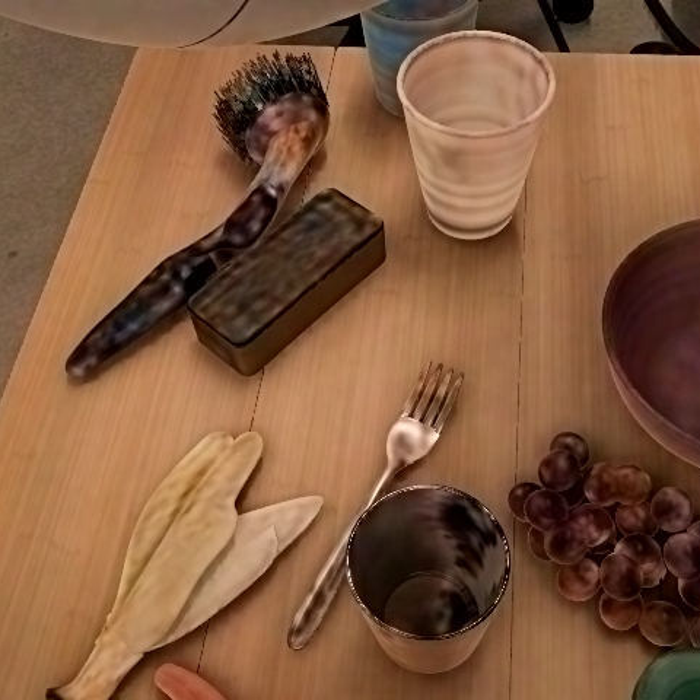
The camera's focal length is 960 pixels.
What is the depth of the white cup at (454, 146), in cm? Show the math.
True size: about 11.6 cm
Edge pixels: (430, 217), (494, 32)
Apparent size = sqrt((494 - 430)^2 + (217 - 32)^2) = 196 px
Distance from the camera = focal length * true size / apparent size = 960 * 11.6 / 196 = 56.8 cm
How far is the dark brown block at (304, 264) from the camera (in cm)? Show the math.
True size: about 12.7 cm
Edge pixels: (208, 348), (367, 210)
Apparent size = sqrt((367 - 208)^2 + (348 - 210)^2) = 211 px
Distance from the camera = focal length * true size / apparent size = 960 * 12.7 / 211 = 57.8 cm
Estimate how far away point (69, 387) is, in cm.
56.2
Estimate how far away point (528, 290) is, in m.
0.585
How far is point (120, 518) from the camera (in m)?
0.512
